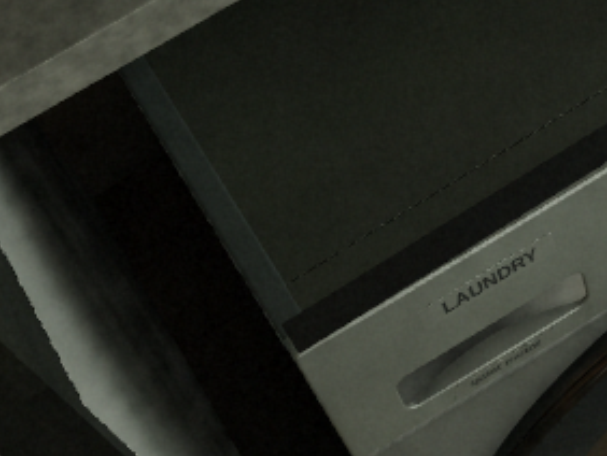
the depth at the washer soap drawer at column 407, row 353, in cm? 89.1 cm.
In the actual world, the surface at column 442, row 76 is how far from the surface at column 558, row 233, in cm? 12.6 cm.
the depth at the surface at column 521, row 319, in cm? 94.7 cm.
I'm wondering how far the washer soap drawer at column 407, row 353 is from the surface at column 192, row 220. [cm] 101.4 cm.
